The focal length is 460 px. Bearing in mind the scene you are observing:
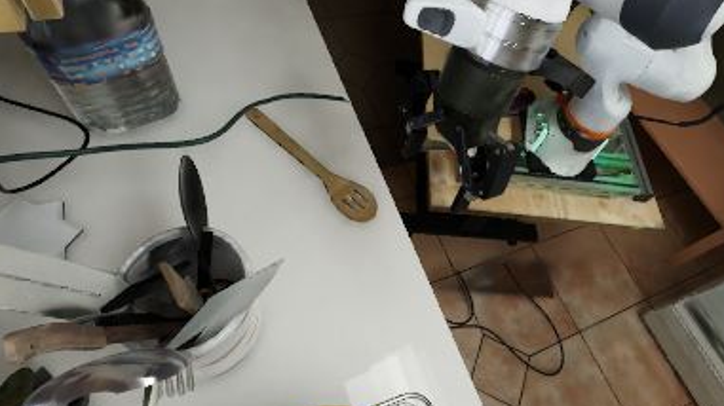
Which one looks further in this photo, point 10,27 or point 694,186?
point 694,186

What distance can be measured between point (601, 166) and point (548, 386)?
2.966 ft

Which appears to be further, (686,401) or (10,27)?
(686,401)

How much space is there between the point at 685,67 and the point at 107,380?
0.891m

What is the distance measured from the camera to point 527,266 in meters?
1.827

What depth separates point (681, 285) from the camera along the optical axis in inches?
73.47

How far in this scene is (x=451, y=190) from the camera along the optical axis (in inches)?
41.87

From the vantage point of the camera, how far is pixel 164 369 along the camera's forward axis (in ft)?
1.190

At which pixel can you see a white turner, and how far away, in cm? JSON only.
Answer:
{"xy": [40, 298], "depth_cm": 44.4}

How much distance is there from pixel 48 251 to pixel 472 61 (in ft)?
2.058

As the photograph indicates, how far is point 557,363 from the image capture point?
1.667 metres

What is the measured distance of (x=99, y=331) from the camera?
0.436 metres

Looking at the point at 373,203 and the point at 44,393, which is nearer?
the point at 44,393

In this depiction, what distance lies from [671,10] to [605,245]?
1841mm

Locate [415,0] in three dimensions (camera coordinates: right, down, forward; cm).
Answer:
(4.6, -16.6, 35.4)

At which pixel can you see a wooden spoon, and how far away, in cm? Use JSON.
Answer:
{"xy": [341, 186], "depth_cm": 78.0}

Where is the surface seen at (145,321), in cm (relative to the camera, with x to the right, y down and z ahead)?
(-21.4, 11.6, 51.1)

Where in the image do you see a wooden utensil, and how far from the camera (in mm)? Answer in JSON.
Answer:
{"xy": [48, 340], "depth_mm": 351}

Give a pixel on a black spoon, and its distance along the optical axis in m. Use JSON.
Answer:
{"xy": [200, 221], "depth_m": 0.545}

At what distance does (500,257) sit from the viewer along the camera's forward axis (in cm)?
183.2

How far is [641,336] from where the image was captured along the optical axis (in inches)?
68.72
